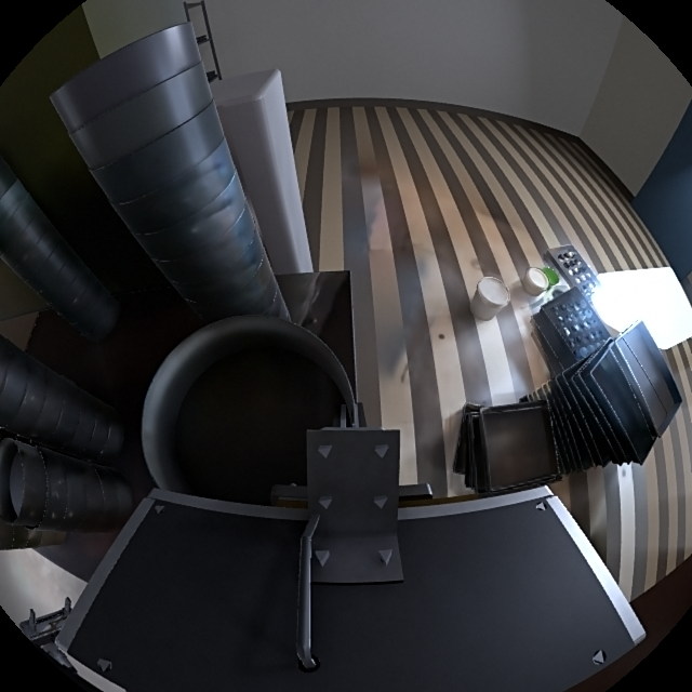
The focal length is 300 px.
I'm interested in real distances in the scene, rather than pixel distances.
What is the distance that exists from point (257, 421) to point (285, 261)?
73.1 centimetres

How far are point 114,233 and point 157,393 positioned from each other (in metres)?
0.630

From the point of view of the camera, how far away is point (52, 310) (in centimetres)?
73.6

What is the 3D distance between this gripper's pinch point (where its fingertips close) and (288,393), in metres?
0.059

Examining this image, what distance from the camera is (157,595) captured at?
0.050 m

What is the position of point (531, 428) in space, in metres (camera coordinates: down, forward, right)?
(0.346, 1.049, 0.777)

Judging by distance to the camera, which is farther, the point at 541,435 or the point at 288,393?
the point at 541,435

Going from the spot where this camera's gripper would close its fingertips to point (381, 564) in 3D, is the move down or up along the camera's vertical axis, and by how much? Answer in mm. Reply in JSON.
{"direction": "down", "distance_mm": 17}

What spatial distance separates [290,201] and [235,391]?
27.07 inches

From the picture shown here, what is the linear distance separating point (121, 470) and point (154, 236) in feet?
1.895

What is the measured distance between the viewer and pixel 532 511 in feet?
0.266

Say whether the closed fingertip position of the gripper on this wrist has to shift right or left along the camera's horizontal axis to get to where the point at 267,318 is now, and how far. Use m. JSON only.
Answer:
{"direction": "left", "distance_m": 0.060}

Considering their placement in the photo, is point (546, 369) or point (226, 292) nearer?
point (226, 292)

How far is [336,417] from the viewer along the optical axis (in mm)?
181

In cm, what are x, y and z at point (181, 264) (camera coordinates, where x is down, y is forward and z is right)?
(-10.0, 31.8, -20.2)

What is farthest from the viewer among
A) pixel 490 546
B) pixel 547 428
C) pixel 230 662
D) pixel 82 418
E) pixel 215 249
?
pixel 547 428

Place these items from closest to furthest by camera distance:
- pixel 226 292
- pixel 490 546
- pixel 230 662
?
pixel 230 662 → pixel 490 546 → pixel 226 292

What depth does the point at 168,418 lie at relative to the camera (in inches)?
8.18

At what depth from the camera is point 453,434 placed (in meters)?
1.268

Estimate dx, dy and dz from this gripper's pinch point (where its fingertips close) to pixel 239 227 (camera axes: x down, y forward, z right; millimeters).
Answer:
(-194, 137, -136)

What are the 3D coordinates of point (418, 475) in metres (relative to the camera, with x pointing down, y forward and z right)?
(0.566, 1.196, 0.320)

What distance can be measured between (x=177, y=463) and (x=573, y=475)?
1706mm

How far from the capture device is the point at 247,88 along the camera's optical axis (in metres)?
0.444

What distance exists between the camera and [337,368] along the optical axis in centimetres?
20.4

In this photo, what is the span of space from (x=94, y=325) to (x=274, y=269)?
580 mm

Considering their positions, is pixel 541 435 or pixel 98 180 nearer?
pixel 98 180

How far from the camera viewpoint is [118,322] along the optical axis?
2.272 ft
